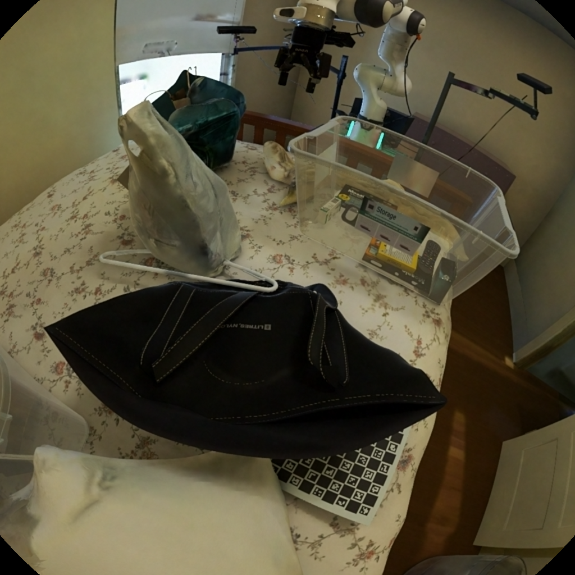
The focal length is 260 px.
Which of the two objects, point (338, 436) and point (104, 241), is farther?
point (104, 241)

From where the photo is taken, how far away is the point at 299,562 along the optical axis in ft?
0.699

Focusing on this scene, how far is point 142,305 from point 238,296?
6.30 inches

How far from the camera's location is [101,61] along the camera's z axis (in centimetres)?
67.5

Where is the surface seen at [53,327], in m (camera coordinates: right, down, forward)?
(-0.251, 0.043, 0.199)

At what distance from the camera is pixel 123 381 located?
23.8cm

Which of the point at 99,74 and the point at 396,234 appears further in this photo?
the point at 99,74

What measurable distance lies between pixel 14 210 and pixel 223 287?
1228 mm

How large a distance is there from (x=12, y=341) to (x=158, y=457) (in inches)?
18.49

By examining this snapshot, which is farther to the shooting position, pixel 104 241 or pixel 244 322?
pixel 104 241

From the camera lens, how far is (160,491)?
0.186 metres

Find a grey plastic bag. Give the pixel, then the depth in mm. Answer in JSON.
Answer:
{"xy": [198, 214], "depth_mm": 445}

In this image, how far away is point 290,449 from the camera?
0.703 feet

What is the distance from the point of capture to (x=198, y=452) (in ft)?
1.182

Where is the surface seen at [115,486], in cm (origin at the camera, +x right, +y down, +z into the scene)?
(-16.7, 19.3, 16.2)

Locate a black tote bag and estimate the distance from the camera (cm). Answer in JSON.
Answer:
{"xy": [205, 356], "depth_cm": 33.1}

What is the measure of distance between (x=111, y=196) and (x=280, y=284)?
67.9 cm

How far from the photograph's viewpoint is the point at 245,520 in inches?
8.16

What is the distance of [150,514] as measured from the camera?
0.156 meters

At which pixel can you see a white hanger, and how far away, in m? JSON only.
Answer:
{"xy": [126, 251], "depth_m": 0.538}
